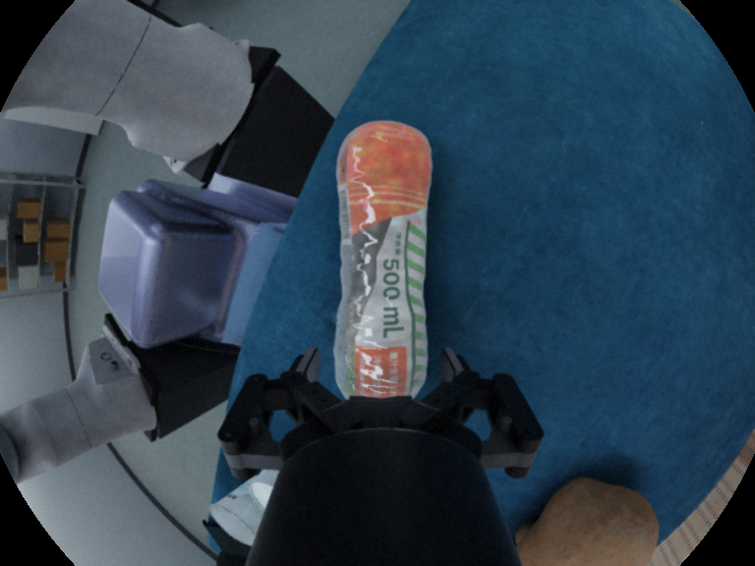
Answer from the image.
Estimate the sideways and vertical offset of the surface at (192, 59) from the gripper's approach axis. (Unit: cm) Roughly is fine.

17 cm to the left and 26 cm up

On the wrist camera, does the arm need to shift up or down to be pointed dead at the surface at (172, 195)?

up

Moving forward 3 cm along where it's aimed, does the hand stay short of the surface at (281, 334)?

yes

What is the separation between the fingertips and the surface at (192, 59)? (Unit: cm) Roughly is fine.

31 cm

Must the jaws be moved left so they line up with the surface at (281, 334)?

yes

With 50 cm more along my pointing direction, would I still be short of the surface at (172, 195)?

no

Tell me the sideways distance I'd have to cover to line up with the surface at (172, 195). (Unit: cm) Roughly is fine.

34 cm to the left

